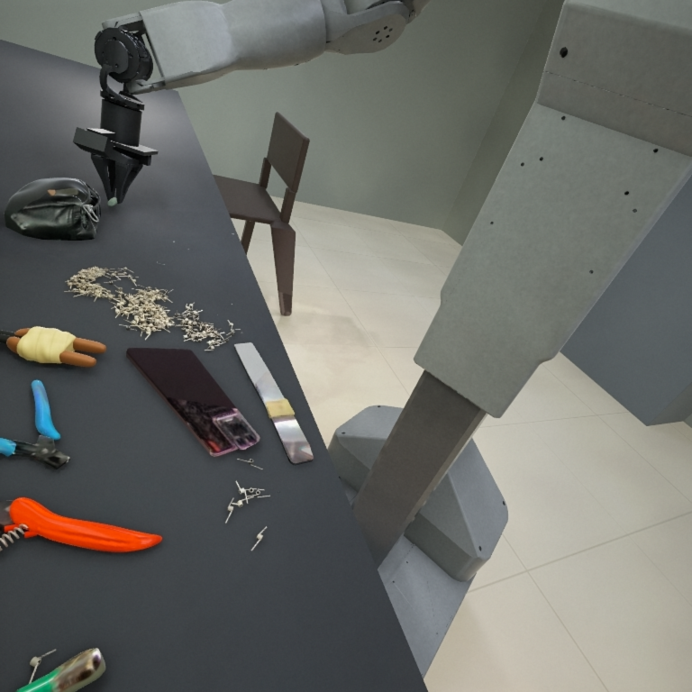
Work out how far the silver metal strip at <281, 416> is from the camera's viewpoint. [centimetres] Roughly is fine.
44 centimetres.
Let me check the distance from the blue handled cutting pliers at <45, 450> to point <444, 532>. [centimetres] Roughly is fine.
87 centimetres.
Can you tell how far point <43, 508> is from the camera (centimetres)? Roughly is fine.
29 centimetres.
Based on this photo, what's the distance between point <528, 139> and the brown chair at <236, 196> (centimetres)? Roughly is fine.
174 centimetres.
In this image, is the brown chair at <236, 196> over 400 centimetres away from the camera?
No.
